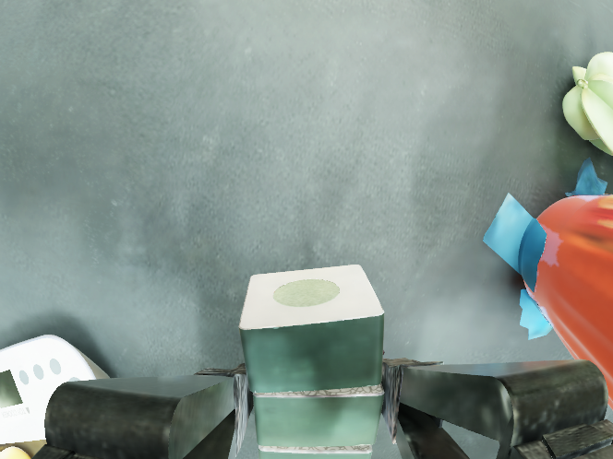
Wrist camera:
**Question:** Guess how far the point at 349,453 is from the lens. I need it in inches. A rough figure will do. Number only.
**Answer:** 4

**Question:** Depth reading at the green block at pixel 330,317 in inches? A rough figure will do. Number only.
**Answer:** 3

**Question:** Find the real distance, not the image one, between the green block at pixel 330,317 and the point at 349,453. I need it in inches. A rough figure will do. Number only.
**Answer:** 2

**Question:** If I drew a straight line from the point at 582,272 to the point at 48,268, how long would it be in inches? A rough figure will do. Number only.
**Answer:** 10

**Question:** In this picture, how far from the camera is the point at 582,272 in inches? A rough figure will do. Number only.
**Answer:** 4

